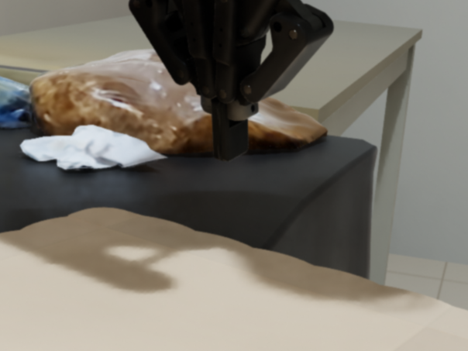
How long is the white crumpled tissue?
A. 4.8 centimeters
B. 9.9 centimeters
B
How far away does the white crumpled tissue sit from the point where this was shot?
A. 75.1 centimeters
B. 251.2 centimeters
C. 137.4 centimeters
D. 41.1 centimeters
A
